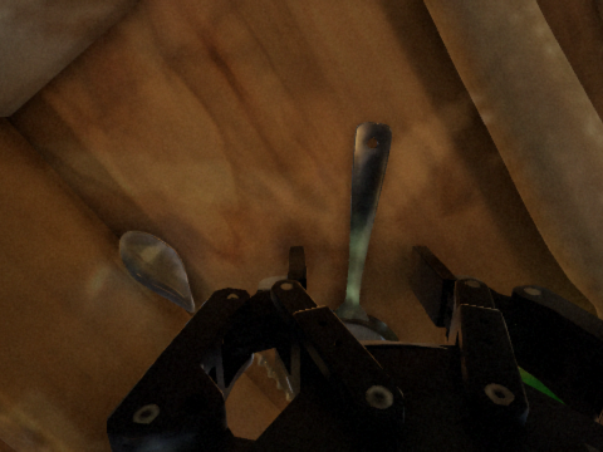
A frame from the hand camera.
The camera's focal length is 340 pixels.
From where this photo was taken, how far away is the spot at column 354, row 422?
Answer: 2.7 inches
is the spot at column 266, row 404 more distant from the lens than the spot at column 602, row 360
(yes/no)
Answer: Yes
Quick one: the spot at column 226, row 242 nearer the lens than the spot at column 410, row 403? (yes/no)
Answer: No
